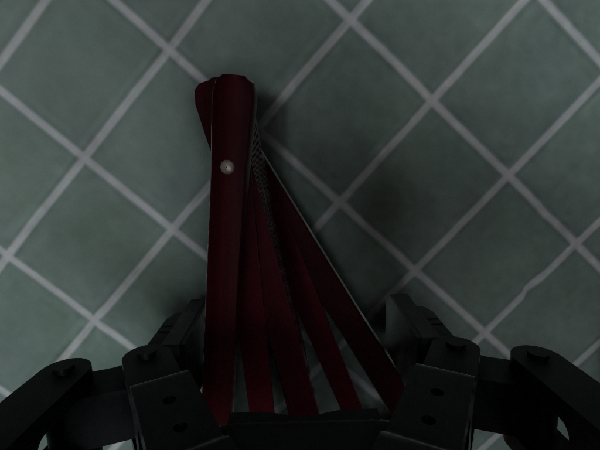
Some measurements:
the folding fan at pixel (266, 264) depth estimate:
12.5 centimetres
the spot at pixel (80, 258) depth:
14.9 centimetres
estimated depth of the spot at pixel (204, 311):
13.7 centimetres
less depth (the spot at pixel (544, 207) vs the spot at pixel (442, 418)):
The spot at pixel (442, 418)
